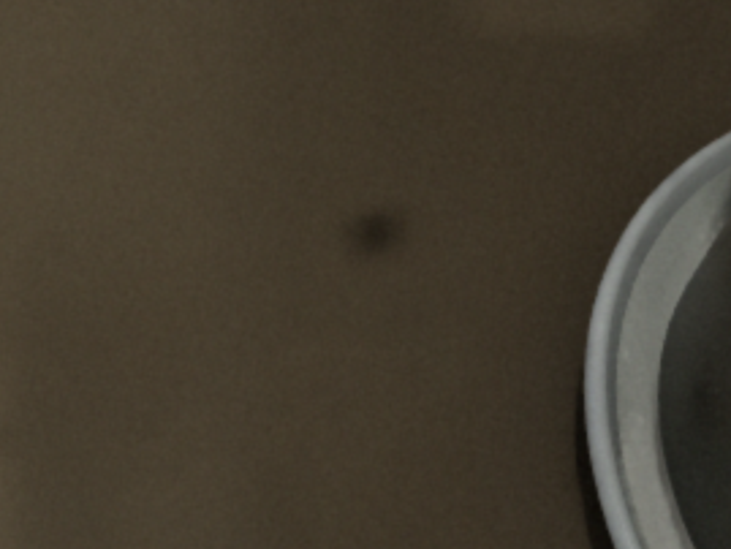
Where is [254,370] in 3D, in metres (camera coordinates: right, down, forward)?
(-0.026, 0.023, 0.201)

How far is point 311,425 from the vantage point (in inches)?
7.74

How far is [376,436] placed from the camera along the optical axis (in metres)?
0.20

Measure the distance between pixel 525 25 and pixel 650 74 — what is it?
0.124 feet

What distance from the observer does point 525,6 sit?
288 mm

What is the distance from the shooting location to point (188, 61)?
0.814 ft

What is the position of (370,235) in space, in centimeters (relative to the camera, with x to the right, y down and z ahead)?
(0.0, -0.9, 22.9)

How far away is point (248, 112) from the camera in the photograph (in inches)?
9.55

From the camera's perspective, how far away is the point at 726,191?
0.23 m

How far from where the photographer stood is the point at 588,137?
0.26 m

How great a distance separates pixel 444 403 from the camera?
0.21 m

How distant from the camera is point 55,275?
0.662 feet

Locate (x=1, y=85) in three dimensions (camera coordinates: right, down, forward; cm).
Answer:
(-9.9, -5.2, 22.9)
